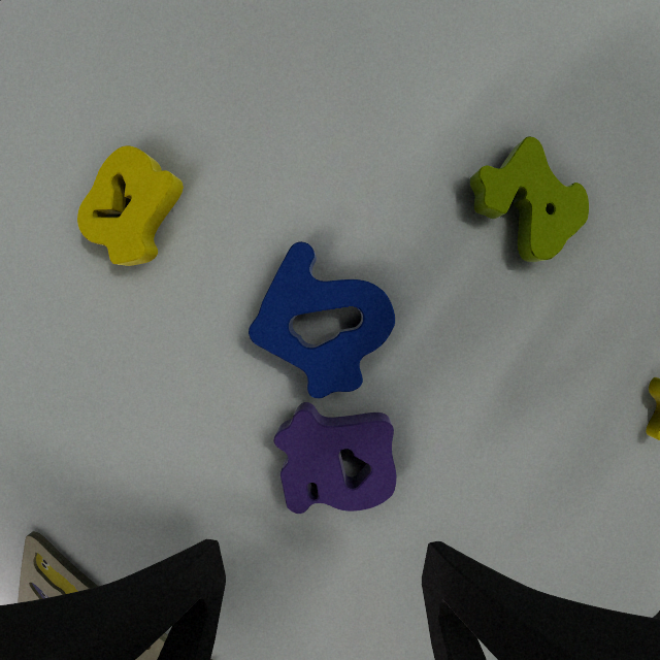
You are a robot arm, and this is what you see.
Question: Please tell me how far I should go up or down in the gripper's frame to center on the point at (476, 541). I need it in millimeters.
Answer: down: 27 mm

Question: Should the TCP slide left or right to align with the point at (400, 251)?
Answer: right

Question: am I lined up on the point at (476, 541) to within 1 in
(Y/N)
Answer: N

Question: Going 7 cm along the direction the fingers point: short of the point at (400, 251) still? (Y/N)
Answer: N

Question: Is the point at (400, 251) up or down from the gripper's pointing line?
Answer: up

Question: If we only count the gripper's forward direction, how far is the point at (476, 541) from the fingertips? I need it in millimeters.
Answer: 35 mm

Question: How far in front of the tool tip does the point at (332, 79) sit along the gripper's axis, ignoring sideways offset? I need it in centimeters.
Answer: 3.5 cm

